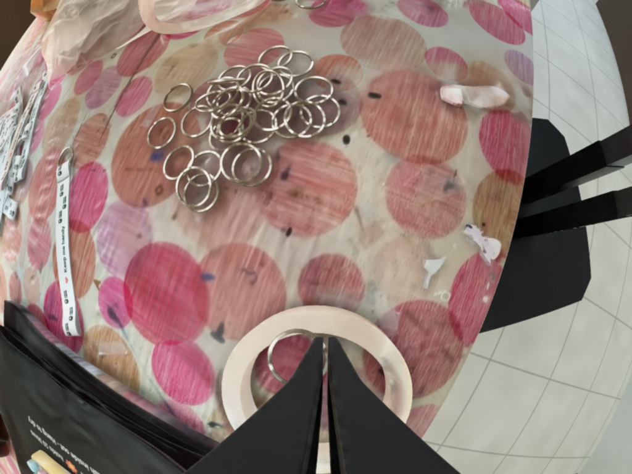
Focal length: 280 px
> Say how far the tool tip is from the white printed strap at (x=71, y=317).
Estimated at 20.0 centimetres.
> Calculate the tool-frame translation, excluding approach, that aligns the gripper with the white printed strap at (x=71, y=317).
The gripper should go 19.4 centimetres left and 3.7 centimetres down.
